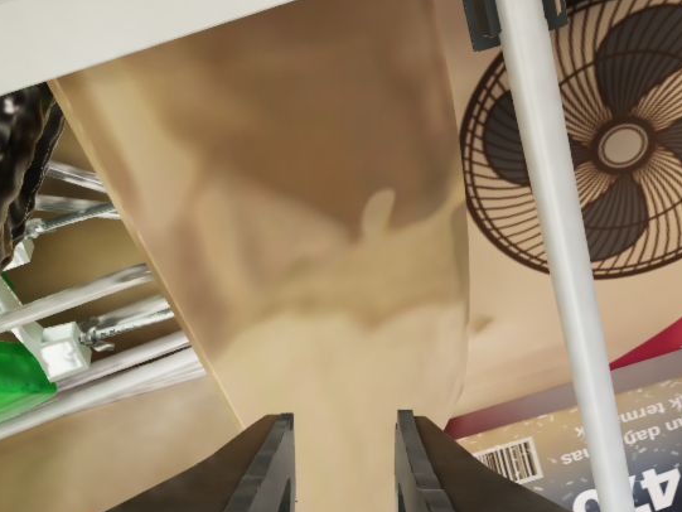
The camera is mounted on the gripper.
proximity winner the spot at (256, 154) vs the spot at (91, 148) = The spot at (91, 148).
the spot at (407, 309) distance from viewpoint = 24 centimeters.
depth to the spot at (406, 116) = 22 centimeters.
